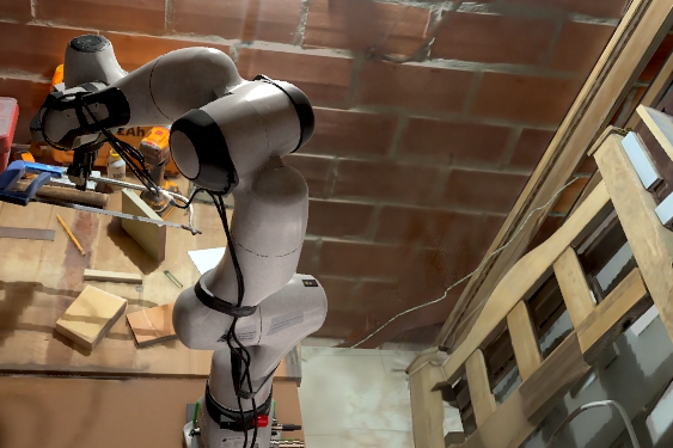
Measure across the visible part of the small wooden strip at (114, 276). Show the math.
Real size: about 12.7 cm
Opposite edges: (83, 274), (142, 279)
Apparent size = sqrt((142 - 83)^2 + (279 - 274)^2) = 59 px
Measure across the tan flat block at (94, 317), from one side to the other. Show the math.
Real size: about 9.9 cm
Opposite edges: (74, 301), (109, 330)
Apparent size = sqrt((109 - 74)^2 + (330 - 301)^2) = 45 px
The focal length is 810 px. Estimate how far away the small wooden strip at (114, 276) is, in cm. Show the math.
Distance from the camera = focal length * real size / apparent size = 810 * 12.7 / 59 = 174.4 cm
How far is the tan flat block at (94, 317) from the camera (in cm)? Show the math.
Distance from the camera = focal length * real size / apparent size = 810 * 9.9 / 45 = 178.2 cm
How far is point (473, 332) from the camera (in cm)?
236.1
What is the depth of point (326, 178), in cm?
225.1
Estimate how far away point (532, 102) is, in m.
2.118
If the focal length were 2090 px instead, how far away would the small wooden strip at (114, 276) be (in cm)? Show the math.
Distance from the camera = focal length * real size / apparent size = 2090 * 12.7 / 59 = 449.9 cm
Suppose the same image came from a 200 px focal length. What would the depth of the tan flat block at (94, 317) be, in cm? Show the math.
Distance from the camera = focal length * real size / apparent size = 200 * 9.9 / 45 = 44.0 cm
